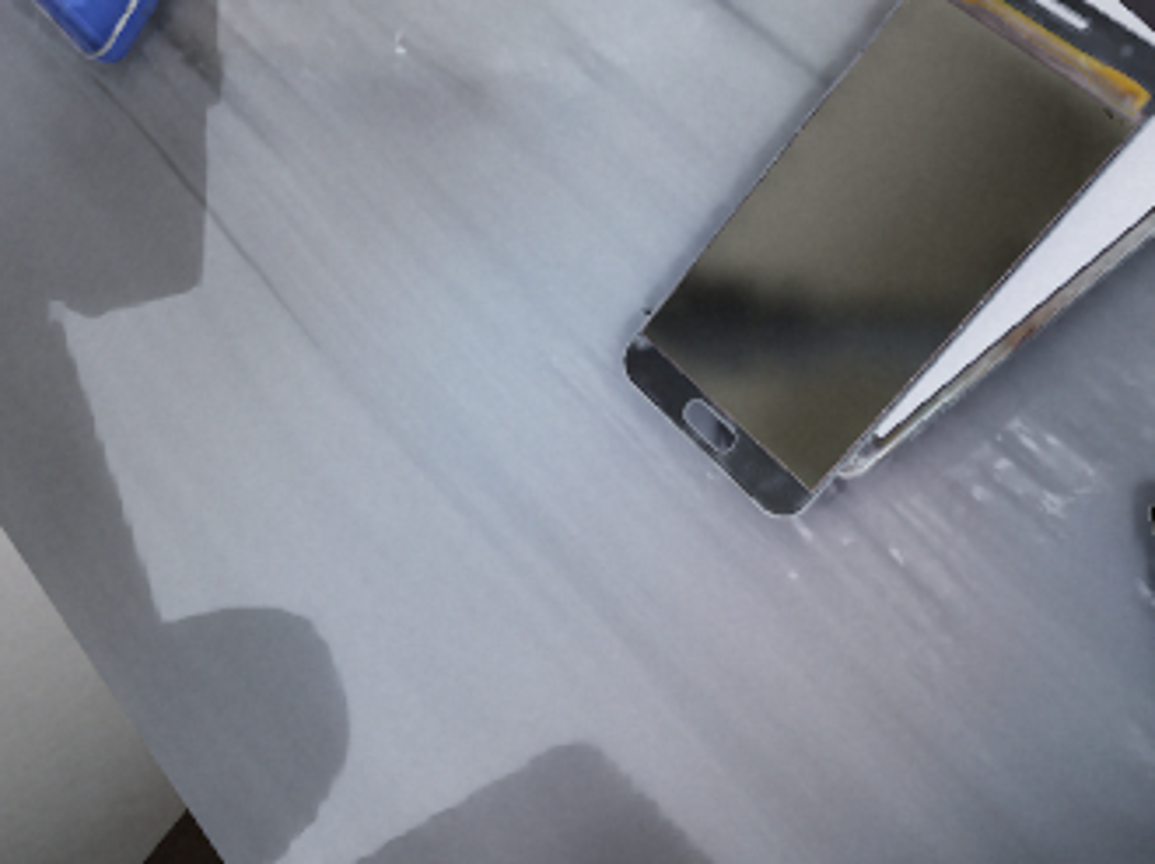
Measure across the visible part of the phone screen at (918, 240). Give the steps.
Actual size ~ 6.7 cm
Endpoints: (795, 131), (990, 304)
Size in pixels = sqrt((990 - 795)**2 + (304 - 131)**2) = 261 px
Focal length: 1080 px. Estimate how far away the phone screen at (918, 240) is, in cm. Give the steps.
Distance = focal length * actual size / size in pixels = 1080 * 6.7 / 261 = 27.7 cm
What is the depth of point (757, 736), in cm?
28.5
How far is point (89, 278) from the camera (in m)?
0.396
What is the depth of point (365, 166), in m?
0.346
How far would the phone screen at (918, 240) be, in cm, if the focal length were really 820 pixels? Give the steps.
Distance = focal length * actual size / size in pixels = 820 * 6.7 / 261 = 21.0 cm
